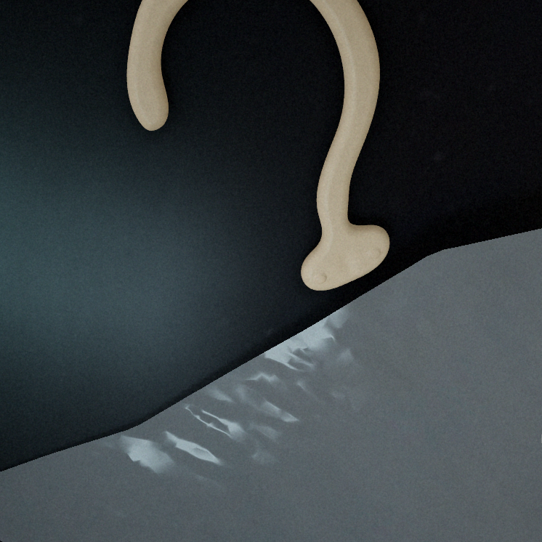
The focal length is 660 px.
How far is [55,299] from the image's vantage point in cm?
15.6

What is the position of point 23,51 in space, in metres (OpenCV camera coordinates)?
(-0.048, -0.043, 0.128)

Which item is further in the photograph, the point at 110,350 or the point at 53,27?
the point at 110,350

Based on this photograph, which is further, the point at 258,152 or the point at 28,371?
the point at 28,371

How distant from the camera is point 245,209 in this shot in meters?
0.151

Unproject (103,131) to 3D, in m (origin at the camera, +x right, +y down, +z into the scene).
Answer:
(-0.035, -0.029, 0.138)

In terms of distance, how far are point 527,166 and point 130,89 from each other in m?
0.092

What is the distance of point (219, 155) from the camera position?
14.4 centimetres

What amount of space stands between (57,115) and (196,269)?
46 millimetres

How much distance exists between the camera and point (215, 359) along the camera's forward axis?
17.1 centimetres

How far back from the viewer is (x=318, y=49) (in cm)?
13.6

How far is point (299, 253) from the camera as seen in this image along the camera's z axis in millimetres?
159

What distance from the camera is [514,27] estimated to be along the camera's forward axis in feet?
0.455

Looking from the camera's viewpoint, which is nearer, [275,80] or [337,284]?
[275,80]

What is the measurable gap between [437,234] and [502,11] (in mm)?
51

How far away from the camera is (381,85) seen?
14.1cm

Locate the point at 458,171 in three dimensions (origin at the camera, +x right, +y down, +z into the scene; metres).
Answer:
(0.044, -0.023, 0.154)

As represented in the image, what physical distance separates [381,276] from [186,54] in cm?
7.1

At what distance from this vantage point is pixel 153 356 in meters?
0.168

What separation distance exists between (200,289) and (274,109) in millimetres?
47

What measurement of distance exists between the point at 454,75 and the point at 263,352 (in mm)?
81
